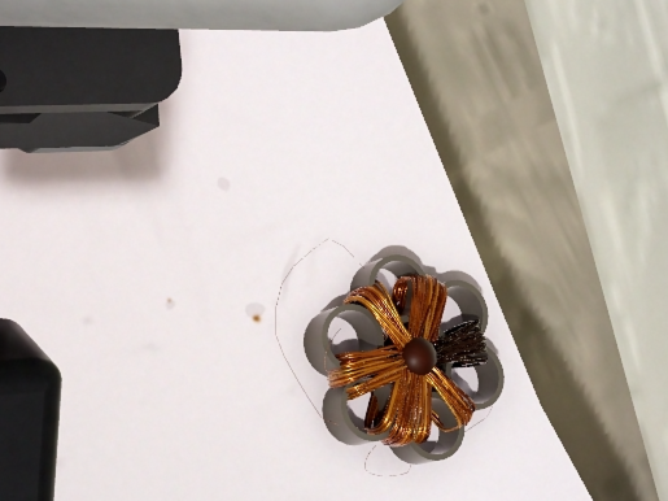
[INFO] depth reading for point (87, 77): 0.333 metres
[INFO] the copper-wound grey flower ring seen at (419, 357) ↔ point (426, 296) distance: 0.020 metres
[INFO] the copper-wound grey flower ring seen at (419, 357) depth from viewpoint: 0.672 metres
